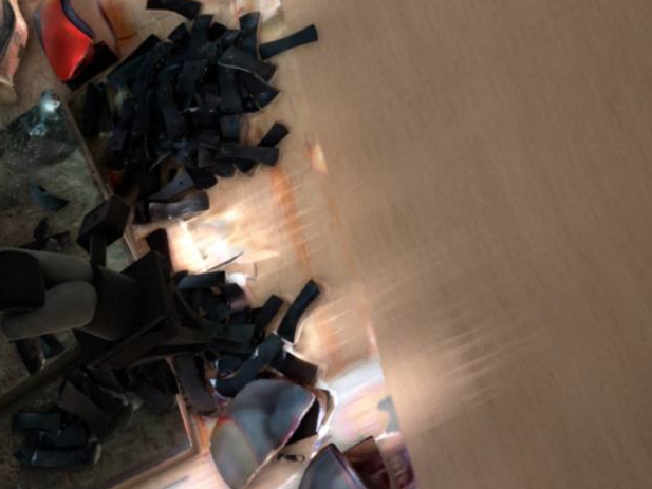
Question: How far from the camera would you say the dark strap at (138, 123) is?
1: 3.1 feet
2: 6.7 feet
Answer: 2: 6.7 feet

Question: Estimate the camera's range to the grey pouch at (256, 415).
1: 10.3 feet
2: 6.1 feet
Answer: 2: 6.1 feet

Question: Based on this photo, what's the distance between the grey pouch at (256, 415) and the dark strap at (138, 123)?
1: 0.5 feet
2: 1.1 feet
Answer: 2: 1.1 feet

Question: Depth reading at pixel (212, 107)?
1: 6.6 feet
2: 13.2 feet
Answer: 1: 6.6 feet

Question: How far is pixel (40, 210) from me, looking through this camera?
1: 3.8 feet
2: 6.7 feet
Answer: 2: 6.7 feet

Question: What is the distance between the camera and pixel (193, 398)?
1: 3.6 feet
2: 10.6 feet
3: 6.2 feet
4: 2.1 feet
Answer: 3: 6.2 feet

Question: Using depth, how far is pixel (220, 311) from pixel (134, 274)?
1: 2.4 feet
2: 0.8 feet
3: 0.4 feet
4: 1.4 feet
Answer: 3: 0.4 feet

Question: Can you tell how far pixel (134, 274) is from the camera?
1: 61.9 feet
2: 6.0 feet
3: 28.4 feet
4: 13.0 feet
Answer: 2: 6.0 feet

